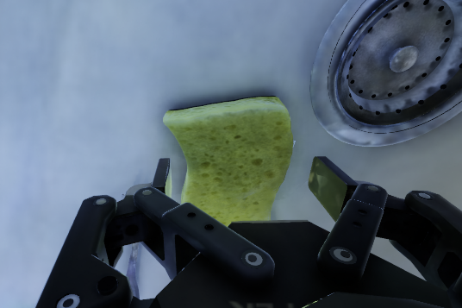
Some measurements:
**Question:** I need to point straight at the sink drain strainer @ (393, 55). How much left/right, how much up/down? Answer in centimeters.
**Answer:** 9.2 to the right, then 6.3 up

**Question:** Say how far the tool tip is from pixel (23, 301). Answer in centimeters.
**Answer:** 30.7

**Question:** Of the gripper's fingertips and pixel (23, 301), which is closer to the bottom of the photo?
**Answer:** pixel (23, 301)

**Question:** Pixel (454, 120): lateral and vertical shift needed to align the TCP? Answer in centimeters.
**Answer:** 14.9 to the right, then 2.3 up

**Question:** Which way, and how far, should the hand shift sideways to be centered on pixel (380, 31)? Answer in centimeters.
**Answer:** 8.4 to the right

